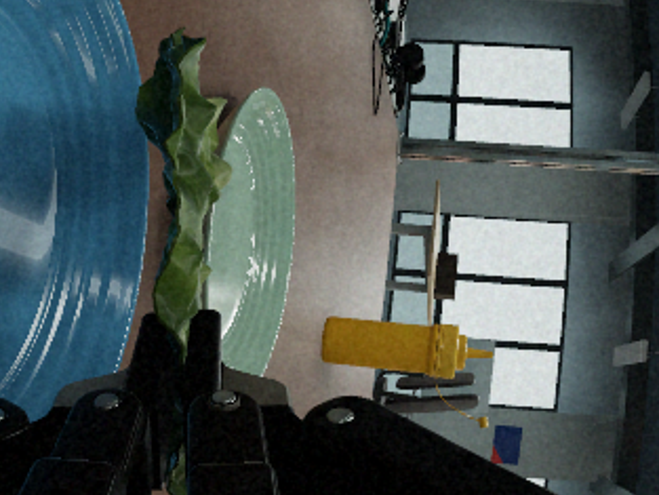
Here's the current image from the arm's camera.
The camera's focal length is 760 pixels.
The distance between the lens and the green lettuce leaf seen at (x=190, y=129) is 14.8 centimetres.
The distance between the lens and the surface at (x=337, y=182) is 92.5 centimetres.
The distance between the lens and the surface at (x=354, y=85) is 100.1 centimetres.
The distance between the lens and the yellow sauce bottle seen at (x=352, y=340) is 90.4 centimetres.
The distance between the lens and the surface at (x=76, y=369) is 27.0 centimetres.
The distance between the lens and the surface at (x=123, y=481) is 10.2 centimetres.
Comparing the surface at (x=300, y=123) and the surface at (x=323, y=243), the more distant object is the surface at (x=323, y=243).
